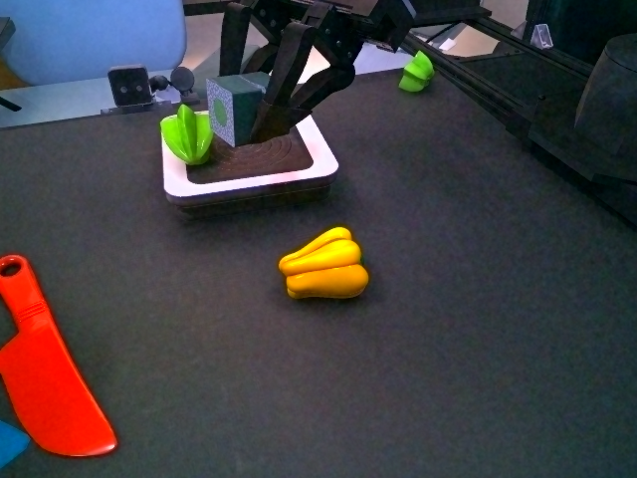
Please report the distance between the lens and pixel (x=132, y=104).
571 mm
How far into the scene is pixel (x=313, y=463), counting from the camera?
259 mm
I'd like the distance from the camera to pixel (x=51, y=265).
376 mm
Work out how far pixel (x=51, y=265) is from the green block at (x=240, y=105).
207 mm
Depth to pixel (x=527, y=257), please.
386 mm
